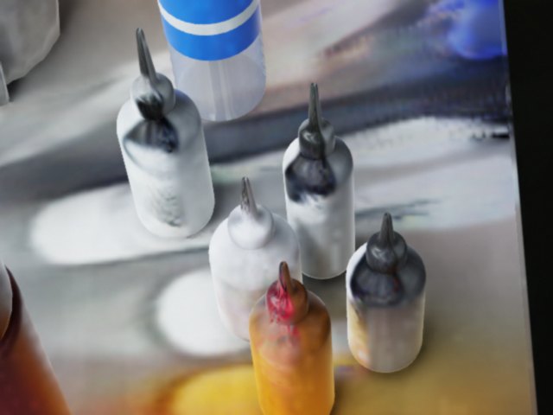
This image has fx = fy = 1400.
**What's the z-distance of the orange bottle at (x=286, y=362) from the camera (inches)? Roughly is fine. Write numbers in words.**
Twenty-nine inches

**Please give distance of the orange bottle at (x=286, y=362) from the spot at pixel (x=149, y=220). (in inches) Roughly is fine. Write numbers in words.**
Seven inches

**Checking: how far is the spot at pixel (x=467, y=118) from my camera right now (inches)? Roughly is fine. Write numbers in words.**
Thirty-six inches

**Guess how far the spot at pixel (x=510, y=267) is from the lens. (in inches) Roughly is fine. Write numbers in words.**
Thirty-four inches

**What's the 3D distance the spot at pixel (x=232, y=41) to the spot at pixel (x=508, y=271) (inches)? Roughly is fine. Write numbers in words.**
Nine inches

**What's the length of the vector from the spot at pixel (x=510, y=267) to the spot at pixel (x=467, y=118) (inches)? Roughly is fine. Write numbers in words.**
Five inches

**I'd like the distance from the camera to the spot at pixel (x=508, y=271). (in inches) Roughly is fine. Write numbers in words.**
Thirty-four inches

